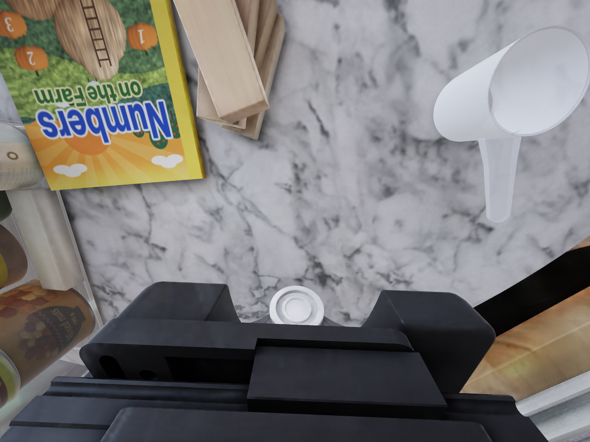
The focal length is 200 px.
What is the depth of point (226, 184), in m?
0.171
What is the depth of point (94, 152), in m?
0.159
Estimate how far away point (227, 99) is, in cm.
9.7
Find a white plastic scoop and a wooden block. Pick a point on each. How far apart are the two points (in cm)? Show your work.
White plastic scoop: pixel (560, 70), depth ≈ 10.4 cm
Wooden block: pixel (242, 82), depth ≈ 9.4 cm
Gap across the image ≈ 16.6 cm
Depth gap = 10.4 − 9.4 = 1.0 cm
Distance = √(gap across the image² + depth gap²) = √(16.6² + 1.0²) = 16.6 cm
